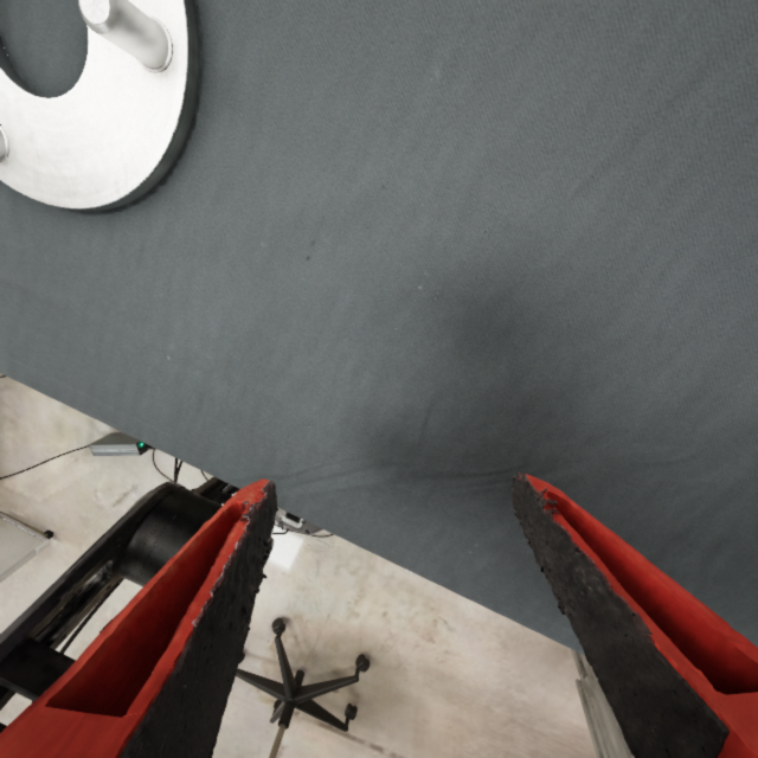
Homework: given the wrist camera view, must the robot's hand move up or down to point directly at point (725, 370)? up
move needed by the fingertips to reach point (719, 184), gripper frame
No need to be exact. right: 12 centimetres / up: 9 centimetres / forward: 6 centimetres
need to line up on point (310, 29), how much each way
No need to be exact. left: 3 centimetres / up: 15 centimetres
does the gripper need to shift left to line up with point (725, 370)
Return a boolean. false
Given the gripper's current pointing direction, how far ahead of the fingertips is point (725, 370)? No need to be exact. 6 centimetres
